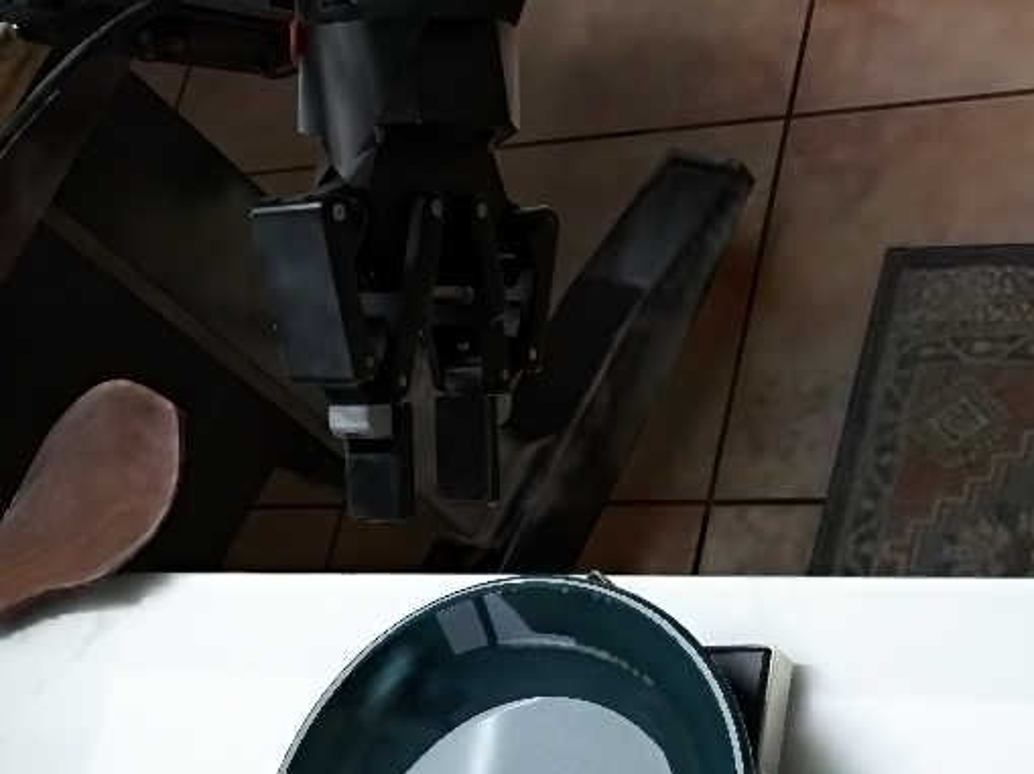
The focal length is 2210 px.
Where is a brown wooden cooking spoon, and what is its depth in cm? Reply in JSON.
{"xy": [82, 517], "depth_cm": 64.2}
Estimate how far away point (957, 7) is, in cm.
179.5
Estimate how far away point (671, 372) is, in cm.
167.9
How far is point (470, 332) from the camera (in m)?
0.75
